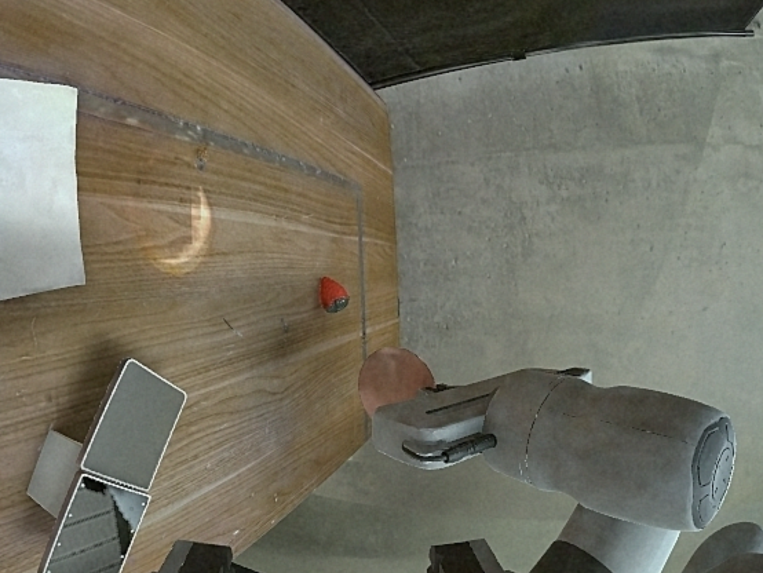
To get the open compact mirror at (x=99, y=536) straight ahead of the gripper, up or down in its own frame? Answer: The gripper should go down.
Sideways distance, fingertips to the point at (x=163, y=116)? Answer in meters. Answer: My estimate is 0.152 meters to the left.
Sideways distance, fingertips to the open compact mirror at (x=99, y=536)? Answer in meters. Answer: My estimate is 0.146 meters to the left.
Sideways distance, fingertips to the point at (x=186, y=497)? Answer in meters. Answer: My estimate is 0.137 meters to the left.
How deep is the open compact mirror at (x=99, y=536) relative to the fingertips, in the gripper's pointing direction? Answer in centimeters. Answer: 11.0 centimeters from the fingertips.
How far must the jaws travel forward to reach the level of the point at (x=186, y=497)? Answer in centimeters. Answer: 25.9 centimeters or so.
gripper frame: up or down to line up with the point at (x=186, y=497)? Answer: The gripper should go down.
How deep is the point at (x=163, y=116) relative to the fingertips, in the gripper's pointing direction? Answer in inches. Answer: That'd be 10.2 inches.
